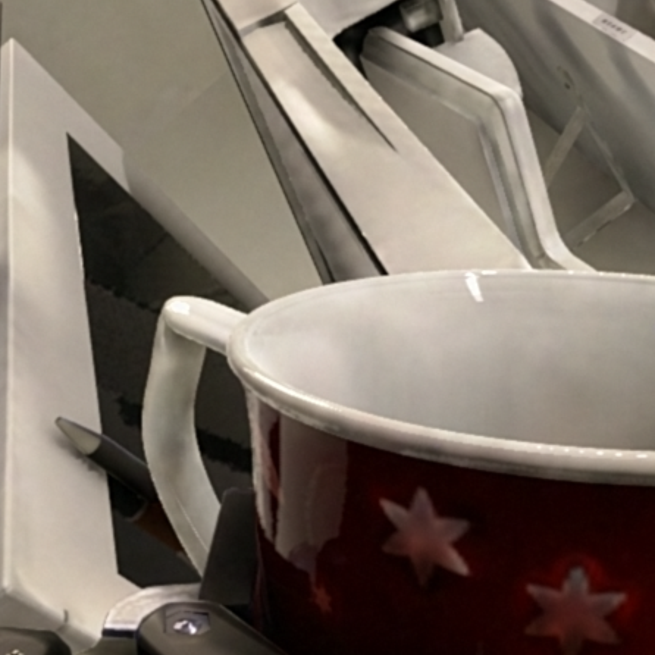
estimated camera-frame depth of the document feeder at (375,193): 337 mm.
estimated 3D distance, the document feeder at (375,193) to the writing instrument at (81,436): 141 mm.
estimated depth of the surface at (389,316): 165 mm.
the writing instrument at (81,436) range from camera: 365 mm.
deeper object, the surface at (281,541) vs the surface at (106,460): The surface at (106,460).
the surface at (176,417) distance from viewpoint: 184 mm.
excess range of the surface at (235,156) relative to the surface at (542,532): 1881 mm.
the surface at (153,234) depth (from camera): 706 mm.
